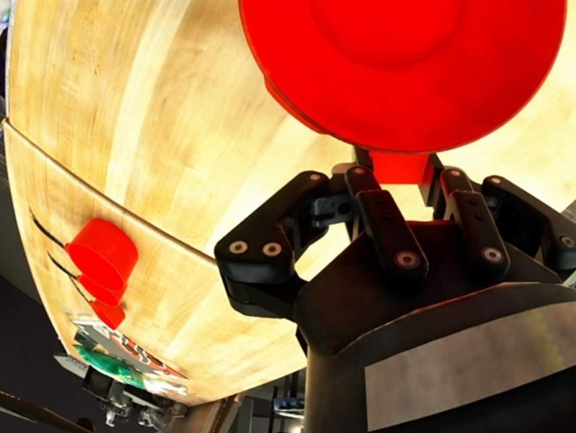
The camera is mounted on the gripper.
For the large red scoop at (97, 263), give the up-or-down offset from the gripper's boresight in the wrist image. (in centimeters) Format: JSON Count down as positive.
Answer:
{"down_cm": 17.9}
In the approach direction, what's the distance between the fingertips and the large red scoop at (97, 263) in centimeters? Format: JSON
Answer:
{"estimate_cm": 6.0}
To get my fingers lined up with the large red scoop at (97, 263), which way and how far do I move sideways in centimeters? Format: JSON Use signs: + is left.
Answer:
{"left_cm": 34.8}
